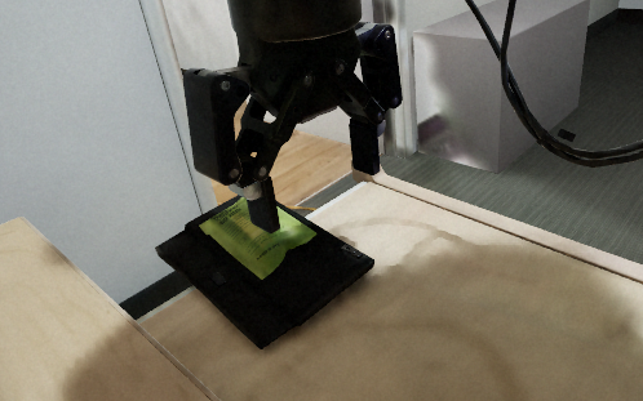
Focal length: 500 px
> How far away from the viewer does the black pouch located at (275, 308) sit? Answer in m.
0.4 m
> If I drew a straight line from the point at (563, 234) to the black pouch located at (275, 308), how long would it be? Answer in m.
1.4 m
> Identify whichever of the point at (509, 246) and the point at (634, 173) lies farther from the camera.
The point at (634, 173)
